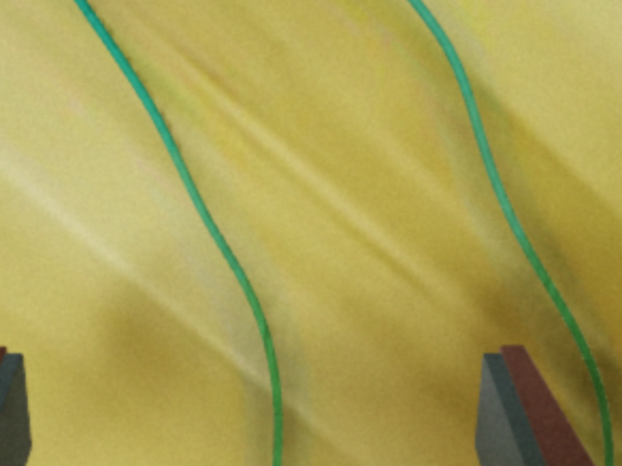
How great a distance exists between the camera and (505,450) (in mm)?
181

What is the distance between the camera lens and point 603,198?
0.905 feet

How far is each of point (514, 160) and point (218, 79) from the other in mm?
71

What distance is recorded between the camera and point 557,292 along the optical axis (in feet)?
0.91

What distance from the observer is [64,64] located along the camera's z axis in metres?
0.26

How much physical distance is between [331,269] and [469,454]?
0.06 metres

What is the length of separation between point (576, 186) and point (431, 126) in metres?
0.04

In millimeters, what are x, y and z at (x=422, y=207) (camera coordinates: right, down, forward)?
(26, -6, 275)

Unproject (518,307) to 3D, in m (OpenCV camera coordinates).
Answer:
(0.051, 0.018, 0.286)

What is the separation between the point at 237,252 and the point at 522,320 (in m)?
0.07

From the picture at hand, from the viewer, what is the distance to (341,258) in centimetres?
27.9

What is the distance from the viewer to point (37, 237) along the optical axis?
274 mm

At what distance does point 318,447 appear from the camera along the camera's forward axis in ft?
0.98

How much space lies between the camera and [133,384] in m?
0.29

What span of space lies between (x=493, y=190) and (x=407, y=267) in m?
0.03

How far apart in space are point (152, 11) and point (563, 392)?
0.14 metres

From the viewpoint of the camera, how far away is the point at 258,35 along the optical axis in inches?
10.17

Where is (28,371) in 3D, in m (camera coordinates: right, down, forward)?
(-0.071, 0.035, 0.288)
